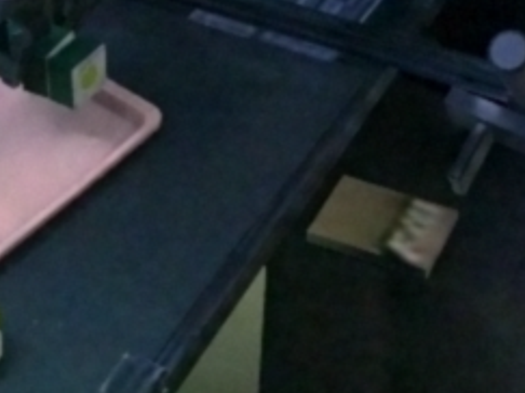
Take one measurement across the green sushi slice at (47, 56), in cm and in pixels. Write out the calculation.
Real size ≈ 4.9 cm
Edges: (32, 92), (60, 28)
Apparent size = sqrt((60 - 32)^2 + (92 - 28)^2) = 70 px
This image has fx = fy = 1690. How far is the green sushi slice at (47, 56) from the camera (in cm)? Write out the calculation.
Distance = focal length * real size / apparent size = 1690 * 4.9 / 70 = 118.3 cm
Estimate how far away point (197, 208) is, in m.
1.184
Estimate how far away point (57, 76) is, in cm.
117.2
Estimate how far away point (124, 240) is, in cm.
114.9
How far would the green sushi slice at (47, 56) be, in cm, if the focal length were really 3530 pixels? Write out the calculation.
Distance = focal length * real size / apparent size = 3530 * 4.9 / 70 = 247.1 cm
